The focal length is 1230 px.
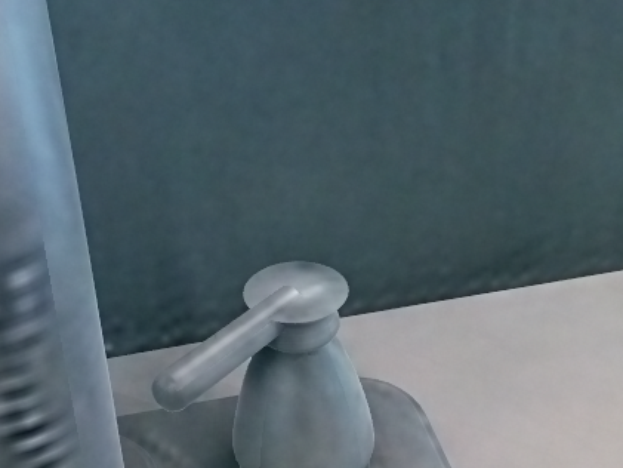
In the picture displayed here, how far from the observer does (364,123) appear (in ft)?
0.939

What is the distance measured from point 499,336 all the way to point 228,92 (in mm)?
90

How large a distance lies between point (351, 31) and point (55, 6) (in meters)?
0.064

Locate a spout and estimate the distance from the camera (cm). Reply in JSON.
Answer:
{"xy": [31, 328], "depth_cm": 10.5}

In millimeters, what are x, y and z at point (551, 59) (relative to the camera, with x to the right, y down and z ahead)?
(55, -40, 289)

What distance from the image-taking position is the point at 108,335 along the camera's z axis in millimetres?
301

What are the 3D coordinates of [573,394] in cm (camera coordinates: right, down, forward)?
(6.0, 3.7, 28.3)

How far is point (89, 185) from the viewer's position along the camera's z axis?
0.911ft

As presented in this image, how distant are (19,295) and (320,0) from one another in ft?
0.575

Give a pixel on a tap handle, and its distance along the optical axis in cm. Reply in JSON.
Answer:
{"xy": [298, 416], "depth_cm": 22.6}

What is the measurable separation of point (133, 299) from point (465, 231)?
0.276ft

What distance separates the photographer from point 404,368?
293 mm

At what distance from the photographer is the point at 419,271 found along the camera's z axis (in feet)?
1.027

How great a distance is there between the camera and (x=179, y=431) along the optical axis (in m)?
0.256

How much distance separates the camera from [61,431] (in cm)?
11.1

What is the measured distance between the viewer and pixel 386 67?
0.918 feet
